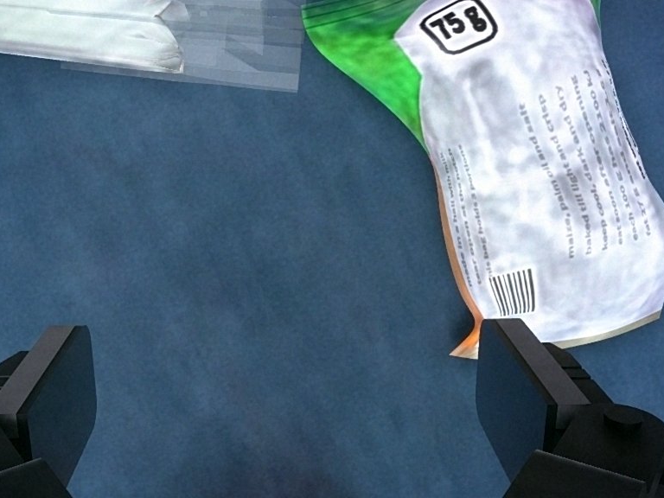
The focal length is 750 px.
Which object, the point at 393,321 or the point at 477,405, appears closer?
the point at 477,405

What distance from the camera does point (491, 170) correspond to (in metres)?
0.240

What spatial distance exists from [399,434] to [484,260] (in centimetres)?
9.0

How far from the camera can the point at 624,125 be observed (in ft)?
0.825

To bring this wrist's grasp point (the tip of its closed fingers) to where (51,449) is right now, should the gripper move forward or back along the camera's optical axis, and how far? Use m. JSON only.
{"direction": "back", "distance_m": 0.032}

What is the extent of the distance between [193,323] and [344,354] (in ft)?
0.203

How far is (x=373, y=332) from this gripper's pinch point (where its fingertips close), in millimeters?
150

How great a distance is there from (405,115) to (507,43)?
0.133ft

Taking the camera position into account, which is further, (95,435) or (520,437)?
(95,435)

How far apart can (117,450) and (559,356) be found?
0.220m

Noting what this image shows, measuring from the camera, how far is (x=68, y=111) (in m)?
0.291

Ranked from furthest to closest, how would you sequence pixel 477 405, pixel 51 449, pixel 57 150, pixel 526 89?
pixel 57 150 → pixel 526 89 → pixel 477 405 → pixel 51 449

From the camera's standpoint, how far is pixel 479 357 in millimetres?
151

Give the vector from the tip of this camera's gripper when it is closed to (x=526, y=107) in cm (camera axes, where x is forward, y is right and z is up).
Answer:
(8.6, 7.0, 6.7)

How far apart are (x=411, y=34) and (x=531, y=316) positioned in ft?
0.349

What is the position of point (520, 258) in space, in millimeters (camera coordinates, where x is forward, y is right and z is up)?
(246, 60, -3)

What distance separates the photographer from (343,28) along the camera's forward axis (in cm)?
25.6

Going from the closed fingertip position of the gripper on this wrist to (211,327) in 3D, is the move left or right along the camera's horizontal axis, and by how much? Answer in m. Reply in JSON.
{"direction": "left", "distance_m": 0.039}

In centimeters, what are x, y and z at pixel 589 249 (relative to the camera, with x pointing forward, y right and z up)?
(24.5, 8.2, 0.0)

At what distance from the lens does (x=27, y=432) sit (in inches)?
4.30

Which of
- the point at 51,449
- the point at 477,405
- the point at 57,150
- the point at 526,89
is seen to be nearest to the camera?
the point at 51,449

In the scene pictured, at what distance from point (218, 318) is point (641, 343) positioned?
0.542 feet

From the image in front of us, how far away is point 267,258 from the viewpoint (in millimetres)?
296

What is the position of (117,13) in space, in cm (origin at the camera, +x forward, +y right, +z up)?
(25.6, -7.4, 8.1)

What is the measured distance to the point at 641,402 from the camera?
11.84 inches

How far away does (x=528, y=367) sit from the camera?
12.5 centimetres

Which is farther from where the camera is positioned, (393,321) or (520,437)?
(393,321)
